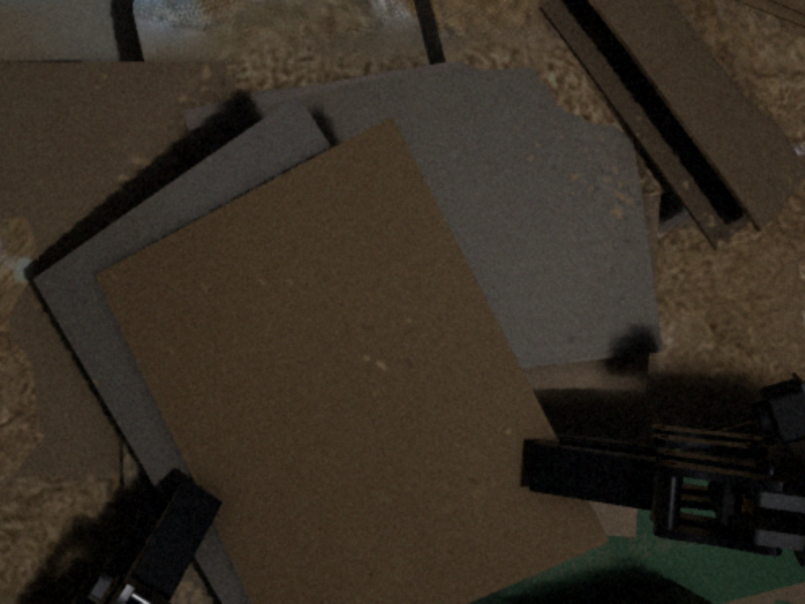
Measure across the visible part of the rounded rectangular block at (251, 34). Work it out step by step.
True size ≈ 16.7 cm
Edge pixels: (144, 57), (413, 1)
Size in pixels = √((413 − 144)² + (57 − 1)²) = 275 px
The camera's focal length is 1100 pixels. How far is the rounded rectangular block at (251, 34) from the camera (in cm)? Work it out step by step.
Distance = focal length × true size / size in pixels = 1100 × 16.7 / 275 = 66.8 cm
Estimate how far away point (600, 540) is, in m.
0.537
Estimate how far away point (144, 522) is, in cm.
60.1
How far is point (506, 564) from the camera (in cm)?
54.5
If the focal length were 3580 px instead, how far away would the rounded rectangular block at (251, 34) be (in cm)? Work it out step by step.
Distance = focal length × true size / size in pixels = 3580 × 16.7 / 275 = 217.4 cm
